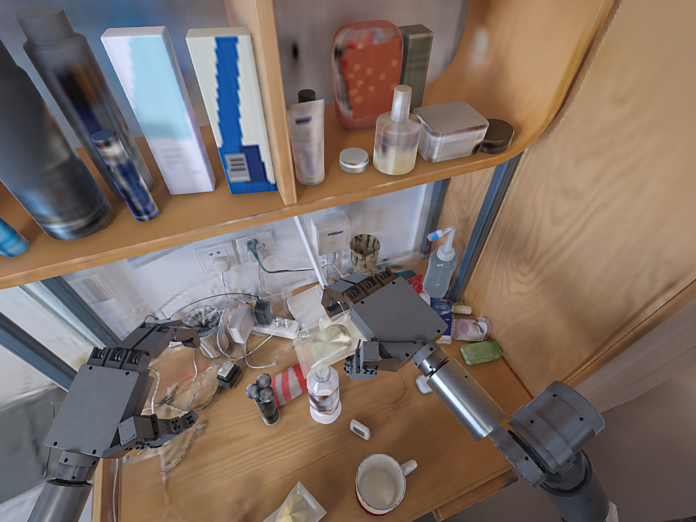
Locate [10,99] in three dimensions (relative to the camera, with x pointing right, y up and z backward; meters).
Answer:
(-0.293, 0.140, -0.314)

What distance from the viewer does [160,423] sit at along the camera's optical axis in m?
0.48

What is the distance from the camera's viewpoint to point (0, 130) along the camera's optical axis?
1.050ft

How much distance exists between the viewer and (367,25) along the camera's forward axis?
1.630ft

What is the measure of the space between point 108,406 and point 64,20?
1.421 ft

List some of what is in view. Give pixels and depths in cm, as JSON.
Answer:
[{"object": "dark blue bottle", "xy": [134, 199], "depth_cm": 41.9}]

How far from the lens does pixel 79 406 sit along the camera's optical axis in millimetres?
472

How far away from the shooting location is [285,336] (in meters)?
0.91

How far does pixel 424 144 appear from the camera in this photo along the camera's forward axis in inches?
20.71

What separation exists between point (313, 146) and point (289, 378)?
57.0 centimetres

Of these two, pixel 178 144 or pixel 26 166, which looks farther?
pixel 178 144

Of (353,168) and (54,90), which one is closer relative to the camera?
(54,90)

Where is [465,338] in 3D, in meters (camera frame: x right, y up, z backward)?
(0.296, -0.195, -0.907)

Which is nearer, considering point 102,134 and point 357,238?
point 102,134

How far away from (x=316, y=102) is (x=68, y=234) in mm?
323

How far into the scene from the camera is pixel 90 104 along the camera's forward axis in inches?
14.87

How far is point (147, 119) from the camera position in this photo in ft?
1.31
